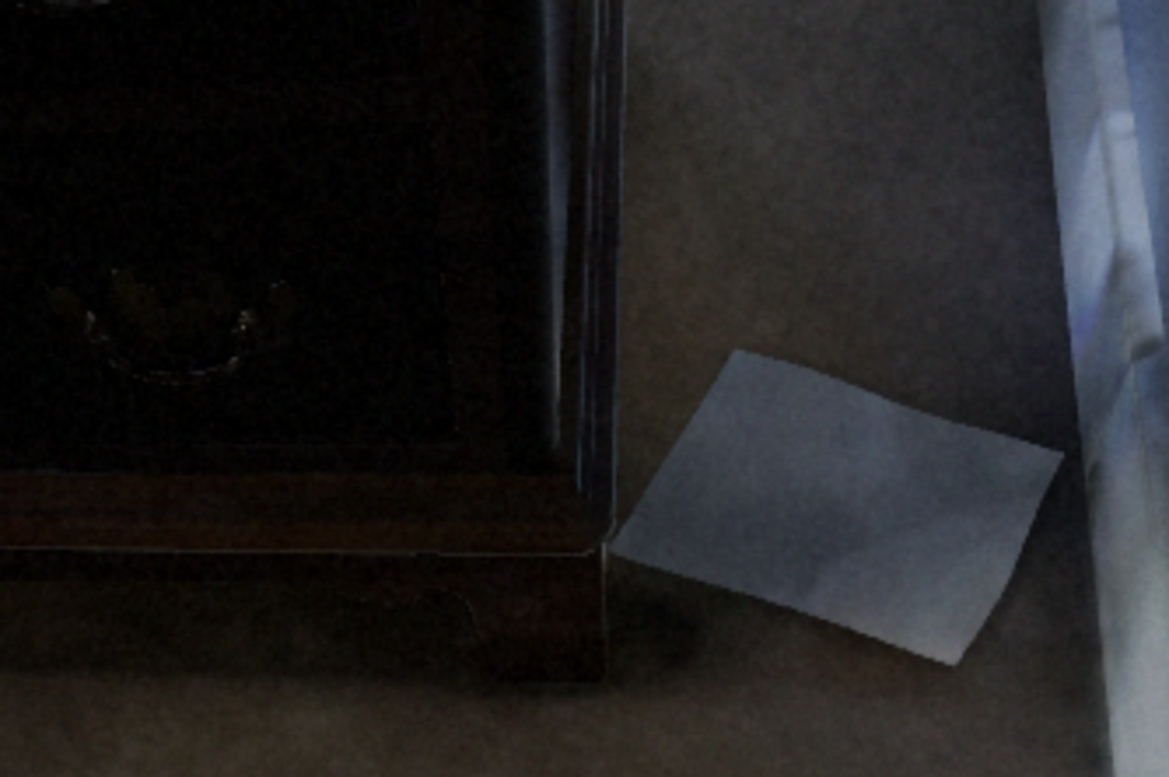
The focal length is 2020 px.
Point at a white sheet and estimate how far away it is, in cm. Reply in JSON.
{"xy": [859, 554], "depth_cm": 93.6}
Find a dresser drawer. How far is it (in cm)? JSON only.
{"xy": [57, 281], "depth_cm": 78.7}
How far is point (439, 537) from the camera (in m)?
0.842
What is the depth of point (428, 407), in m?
0.819
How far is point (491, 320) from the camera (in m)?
0.768
